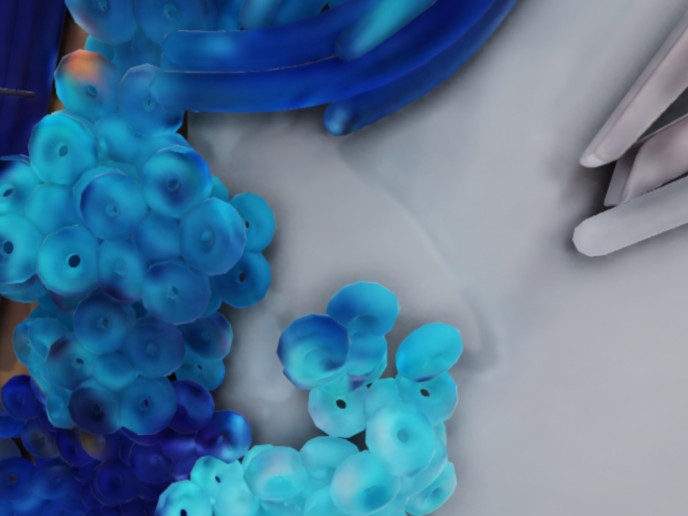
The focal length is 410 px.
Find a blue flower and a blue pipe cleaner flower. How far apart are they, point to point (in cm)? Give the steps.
Blue flower: pixel (32, 221), depth ~ 8.5 cm
Blue pipe cleaner flower: pixel (155, 217), depth ~ 8.3 cm
Gap across the image ~ 2.6 cm
Depth gap = 8.5 - 8.3 = 0.2 cm
Straight-line distance = sqrt(gap across the image**2 + depth gap**2) = sqrt(2.6**2 + 0.2**2) = 2.6 cm
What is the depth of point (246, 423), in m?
0.104
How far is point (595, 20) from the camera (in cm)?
7.1
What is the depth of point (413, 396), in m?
0.086
